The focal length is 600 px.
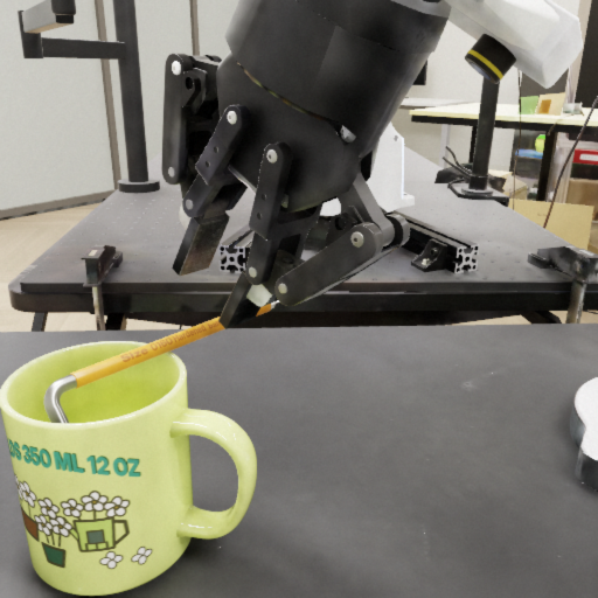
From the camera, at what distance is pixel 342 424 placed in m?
0.428

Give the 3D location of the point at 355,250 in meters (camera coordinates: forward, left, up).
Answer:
(0.234, -0.022, 0.019)

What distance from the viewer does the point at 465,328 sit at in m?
0.589

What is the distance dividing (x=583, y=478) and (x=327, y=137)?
273 millimetres

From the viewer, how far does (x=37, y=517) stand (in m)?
0.274

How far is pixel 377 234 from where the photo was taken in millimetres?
229

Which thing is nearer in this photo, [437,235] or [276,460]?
[276,460]

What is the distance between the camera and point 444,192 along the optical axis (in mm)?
1095

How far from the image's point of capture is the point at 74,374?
0.276 m

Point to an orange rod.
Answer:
(167, 345)

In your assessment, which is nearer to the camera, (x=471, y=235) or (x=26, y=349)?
(x=26, y=349)

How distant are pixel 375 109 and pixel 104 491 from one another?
197mm

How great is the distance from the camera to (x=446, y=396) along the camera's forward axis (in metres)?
0.466

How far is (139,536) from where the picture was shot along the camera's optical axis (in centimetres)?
28.1

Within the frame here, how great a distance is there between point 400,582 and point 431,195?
85.2 centimetres

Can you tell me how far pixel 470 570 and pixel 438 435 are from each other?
4.77 inches

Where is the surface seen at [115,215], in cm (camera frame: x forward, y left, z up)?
(88.5, 27.2, 12.3)

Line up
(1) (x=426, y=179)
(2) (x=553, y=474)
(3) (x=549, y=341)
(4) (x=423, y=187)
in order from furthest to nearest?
(1) (x=426, y=179), (4) (x=423, y=187), (3) (x=549, y=341), (2) (x=553, y=474)
